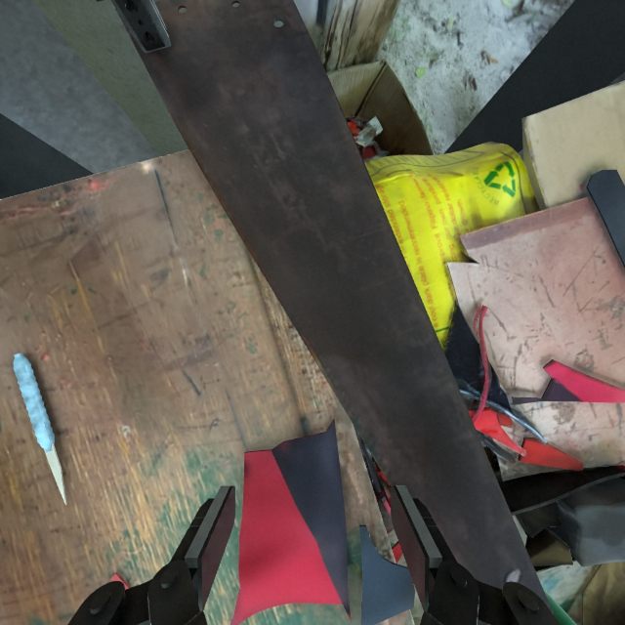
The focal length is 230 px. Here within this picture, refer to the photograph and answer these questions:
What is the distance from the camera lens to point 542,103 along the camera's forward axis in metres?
0.408

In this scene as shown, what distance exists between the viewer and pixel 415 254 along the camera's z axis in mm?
193

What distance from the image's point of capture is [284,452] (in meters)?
0.165

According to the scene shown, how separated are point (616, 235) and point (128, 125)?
4.947 feet

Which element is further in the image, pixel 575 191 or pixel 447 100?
pixel 447 100

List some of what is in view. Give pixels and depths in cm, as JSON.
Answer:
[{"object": "blue-grey offcut", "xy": [385, 603], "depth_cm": 16.5}]

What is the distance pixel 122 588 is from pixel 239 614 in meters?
0.155

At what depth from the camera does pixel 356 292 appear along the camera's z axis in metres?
0.147

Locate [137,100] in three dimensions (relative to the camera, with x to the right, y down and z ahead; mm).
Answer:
(-562, -682, 724)

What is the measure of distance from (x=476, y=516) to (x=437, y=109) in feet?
5.968

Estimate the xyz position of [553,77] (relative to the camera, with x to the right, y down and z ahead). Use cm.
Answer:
(41.1, -40.1, 38.5)

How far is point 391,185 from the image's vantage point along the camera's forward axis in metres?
0.201

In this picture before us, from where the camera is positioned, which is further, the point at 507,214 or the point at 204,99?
the point at 507,214

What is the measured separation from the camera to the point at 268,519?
0.539ft

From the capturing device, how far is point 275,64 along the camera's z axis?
167 mm

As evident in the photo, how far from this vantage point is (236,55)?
0.553 feet

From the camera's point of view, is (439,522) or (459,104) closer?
(439,522)

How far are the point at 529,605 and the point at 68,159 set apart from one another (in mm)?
632
